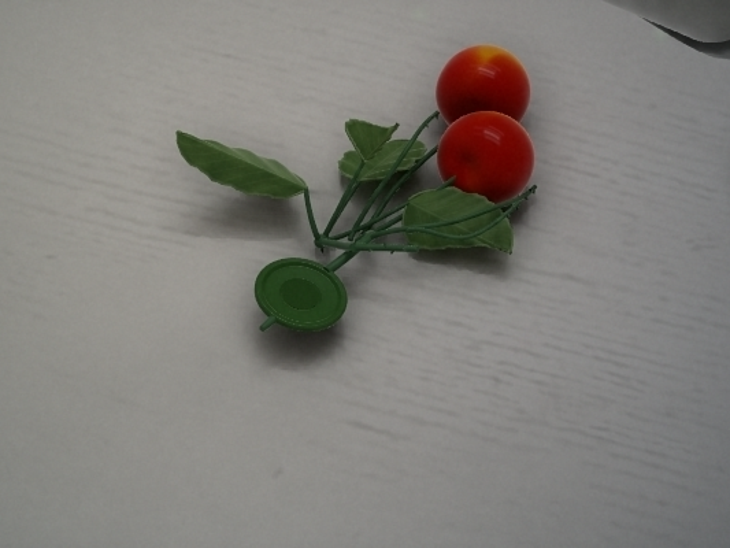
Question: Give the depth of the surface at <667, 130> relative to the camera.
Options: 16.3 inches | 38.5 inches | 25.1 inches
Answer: 25.1 inches

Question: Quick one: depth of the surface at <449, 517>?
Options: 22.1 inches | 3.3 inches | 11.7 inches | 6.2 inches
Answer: 22.1 inches

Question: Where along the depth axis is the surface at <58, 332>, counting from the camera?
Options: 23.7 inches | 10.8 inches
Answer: 23.7 inches

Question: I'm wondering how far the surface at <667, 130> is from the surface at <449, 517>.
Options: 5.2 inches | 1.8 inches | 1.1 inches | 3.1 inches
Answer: 5.2 inches

